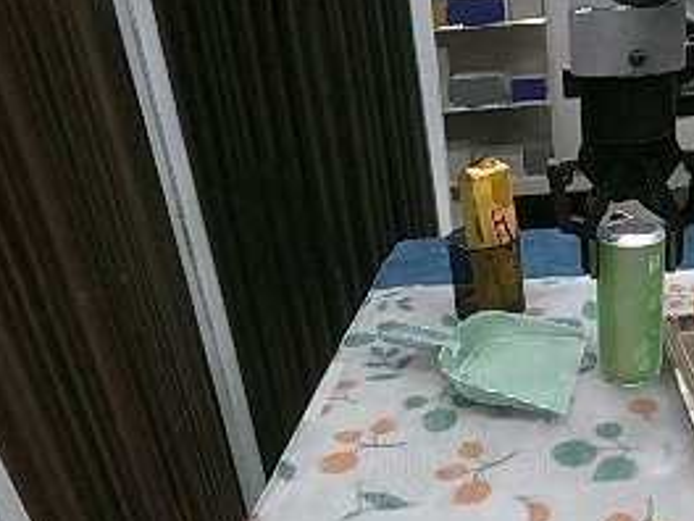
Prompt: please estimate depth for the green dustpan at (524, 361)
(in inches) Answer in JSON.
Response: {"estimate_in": 23.7}

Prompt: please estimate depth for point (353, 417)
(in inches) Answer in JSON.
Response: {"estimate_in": 23.2}

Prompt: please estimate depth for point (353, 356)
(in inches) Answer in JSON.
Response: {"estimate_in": 27.2}

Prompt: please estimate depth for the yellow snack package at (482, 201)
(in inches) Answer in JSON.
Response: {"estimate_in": 25.9}

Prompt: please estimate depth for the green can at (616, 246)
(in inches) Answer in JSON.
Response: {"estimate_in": 19.1}

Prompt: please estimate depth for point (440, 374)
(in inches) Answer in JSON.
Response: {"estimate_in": 24.5}

